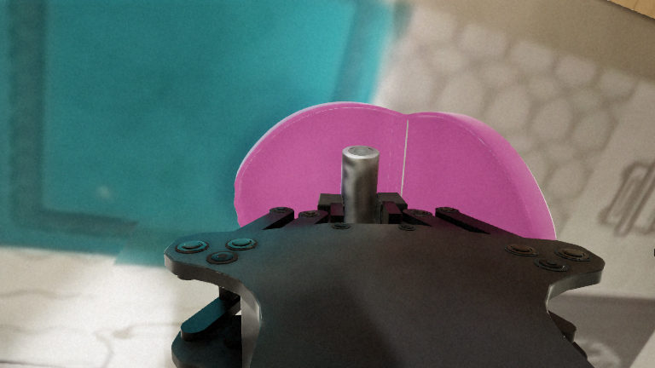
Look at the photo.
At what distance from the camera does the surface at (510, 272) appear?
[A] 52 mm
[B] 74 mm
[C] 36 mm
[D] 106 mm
B

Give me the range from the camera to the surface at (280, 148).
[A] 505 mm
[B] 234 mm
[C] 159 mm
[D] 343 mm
C

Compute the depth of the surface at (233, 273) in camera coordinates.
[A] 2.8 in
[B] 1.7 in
A

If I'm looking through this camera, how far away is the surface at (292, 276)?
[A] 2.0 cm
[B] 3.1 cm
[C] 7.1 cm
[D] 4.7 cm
C

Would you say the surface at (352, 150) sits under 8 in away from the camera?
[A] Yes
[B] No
A

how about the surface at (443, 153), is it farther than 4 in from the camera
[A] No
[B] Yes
B

